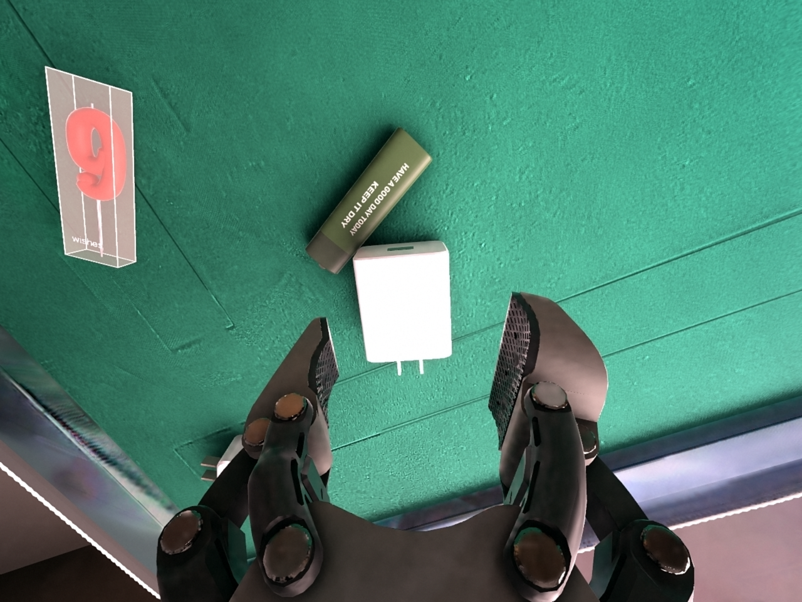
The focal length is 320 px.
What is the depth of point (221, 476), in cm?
8.2
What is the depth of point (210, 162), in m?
0.169
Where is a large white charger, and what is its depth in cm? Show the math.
Pixel: (404, 330)
Edges: (399, 243), (409, 360)
Span in the image = sqrt((409 - 399)^2 + (360 - 243)^2) = 117 px
Actual span ≈ 6.4 cm
Distance from the camera = focal length * actual span / span in the image = 320 * 6.4 / 117 = 17.5 cm
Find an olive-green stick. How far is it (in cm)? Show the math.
Pixel: (344, 225)
Edges: (316, 262), (416, 142)
Span in the image = sqrt((416 - 316)^2 + (262 - 142)^2) = 156 px
Actual span ≈ 8.0 cm
Distance from the camera = focal length * actual span / span in the image = 320 * 8.0 / 156 = 16.4 cm
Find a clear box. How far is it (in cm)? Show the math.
Pixel: (84, 106)
Edges: (88, 79), (107, 265)
Span in the image = sqrt((107 - 88)^2 + (265 - 79)^2) = 187 px
Actual span ≈ 8.8 cm
Distance from the camera = focal length * actual span / span in the image = 320 * 8.8 / 187 = 15.1 cm
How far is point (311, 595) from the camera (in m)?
0.055
